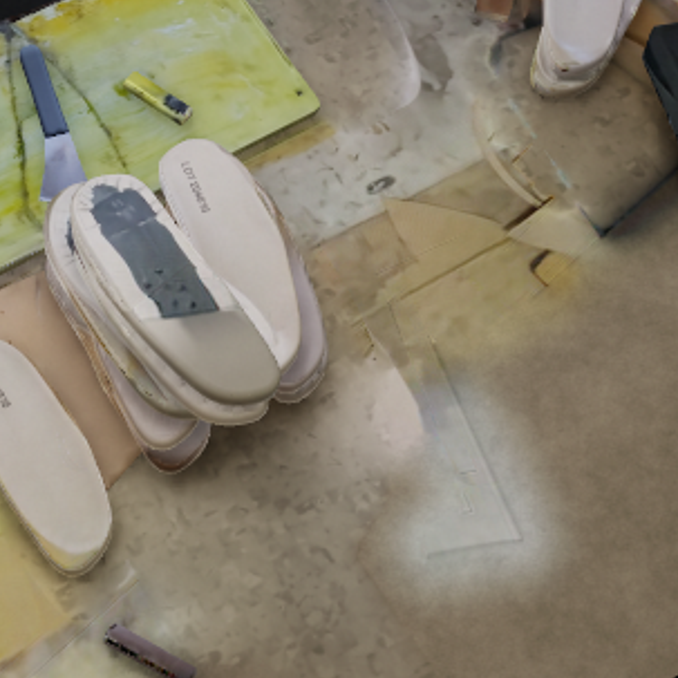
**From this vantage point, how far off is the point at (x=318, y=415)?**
4.9 ft

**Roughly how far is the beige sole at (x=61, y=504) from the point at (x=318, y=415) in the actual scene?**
0.9 ft

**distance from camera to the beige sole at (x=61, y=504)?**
4.6 ft

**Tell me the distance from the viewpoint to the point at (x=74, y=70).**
5.3 ft

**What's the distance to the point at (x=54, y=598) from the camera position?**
4.5 ft

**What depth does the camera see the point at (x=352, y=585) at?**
4.7 ft

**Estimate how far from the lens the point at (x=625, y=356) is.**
5.1 ft

